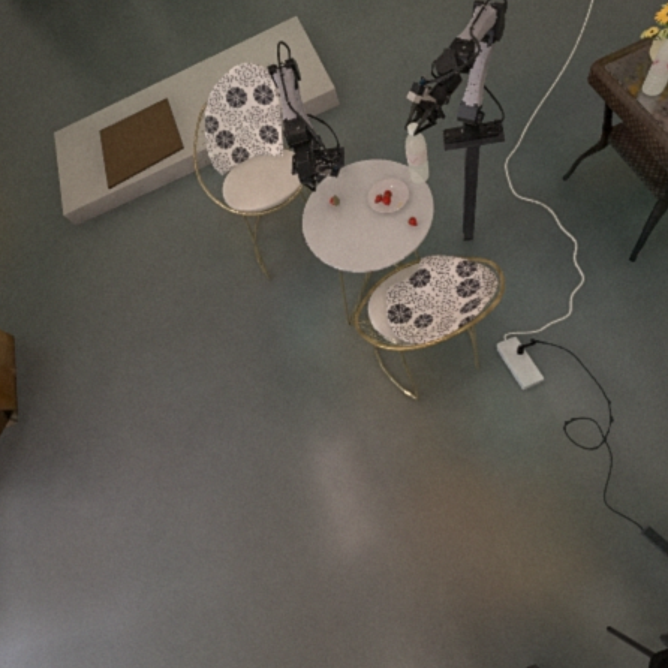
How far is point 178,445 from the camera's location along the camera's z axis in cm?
238.6

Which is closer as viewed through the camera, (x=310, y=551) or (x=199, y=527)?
(x=310, y=551)

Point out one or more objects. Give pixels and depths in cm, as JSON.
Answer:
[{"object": "patterned cushion", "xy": [228, 113], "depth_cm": 216.8}, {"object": "white power strip", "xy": [523, 378], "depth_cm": 209.8}, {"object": "gold wire chair", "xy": [502, 288], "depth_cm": 156.6}, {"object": "water bottle", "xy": [417, 172], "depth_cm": 160.4}]

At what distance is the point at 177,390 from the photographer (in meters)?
2.507

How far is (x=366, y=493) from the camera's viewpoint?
6.888 feet

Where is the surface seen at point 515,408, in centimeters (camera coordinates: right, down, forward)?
(80.3, 32.8, 209.5)

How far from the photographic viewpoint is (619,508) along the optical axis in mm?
1868

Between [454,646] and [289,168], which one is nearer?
[454,646]

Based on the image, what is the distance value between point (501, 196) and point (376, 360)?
1.103 metres

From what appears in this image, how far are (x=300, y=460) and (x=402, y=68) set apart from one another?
2.492 m

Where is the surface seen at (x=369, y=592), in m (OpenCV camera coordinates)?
(0.145, 1.065, 1.951)

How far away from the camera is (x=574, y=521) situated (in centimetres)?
188.4

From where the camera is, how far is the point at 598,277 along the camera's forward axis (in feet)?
7.327

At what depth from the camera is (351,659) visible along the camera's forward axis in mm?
1875

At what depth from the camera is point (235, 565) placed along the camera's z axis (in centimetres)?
210.7

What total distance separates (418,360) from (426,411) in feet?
0.818

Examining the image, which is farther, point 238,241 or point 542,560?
point 238,241

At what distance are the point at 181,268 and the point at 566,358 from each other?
2.119 metres
